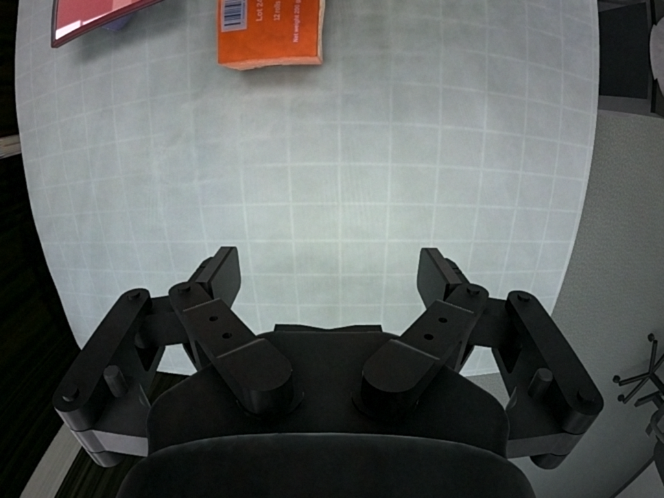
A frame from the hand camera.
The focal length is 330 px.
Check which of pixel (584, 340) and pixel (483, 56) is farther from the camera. pixel (584, 340)
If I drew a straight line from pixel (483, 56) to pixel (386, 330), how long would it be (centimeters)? roughly 31.3 centimeters
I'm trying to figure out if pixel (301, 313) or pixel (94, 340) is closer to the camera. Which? pixel (94, 340)
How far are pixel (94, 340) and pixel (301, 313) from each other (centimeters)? roughly 29.3 centimeters
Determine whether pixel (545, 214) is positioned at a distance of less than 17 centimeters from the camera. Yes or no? no
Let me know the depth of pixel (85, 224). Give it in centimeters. roughly 32.0 centimeters
